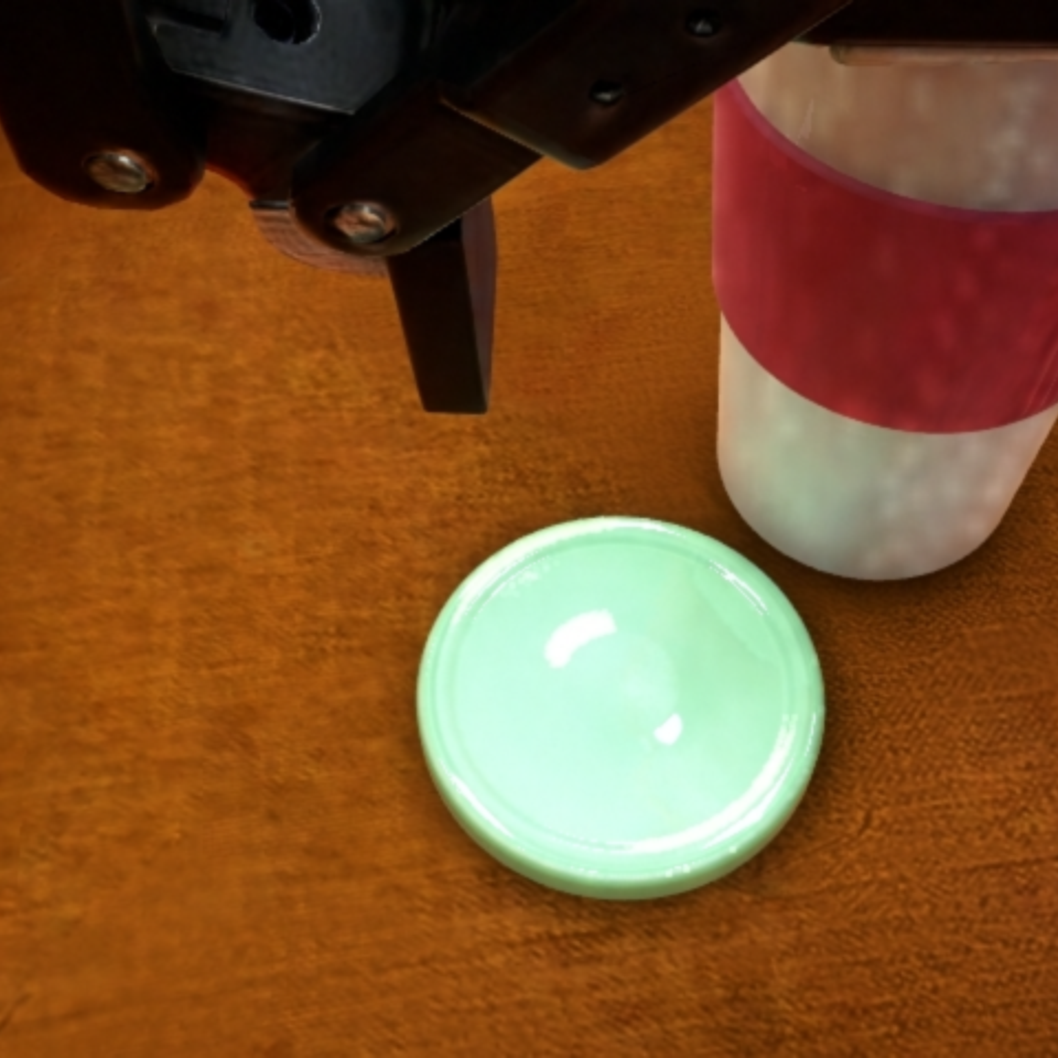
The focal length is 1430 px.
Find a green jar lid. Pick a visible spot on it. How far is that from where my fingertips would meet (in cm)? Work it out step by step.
Where the fingertips would meet: at (857, 394), depth ≈ 17.1 cm
Green jar lid: at (631, 765), depth ≈ 28.7 cm
Ahead = object depth - fingertip depth = 28.7 - 17.1 = 11.6 cm
Right of the fingertips ≈ -1.9 cm
Down from the fingertips ≈ 6.4 cm
Straight-line distance = sqrt(ahead^2 + right^2 + down^2) = sqrt(11.6^2 + (-1.9)^2 + 6.4^2) = 13.4 cm
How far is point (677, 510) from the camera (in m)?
0.333
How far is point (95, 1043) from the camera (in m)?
0.270
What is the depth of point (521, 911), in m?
0.281
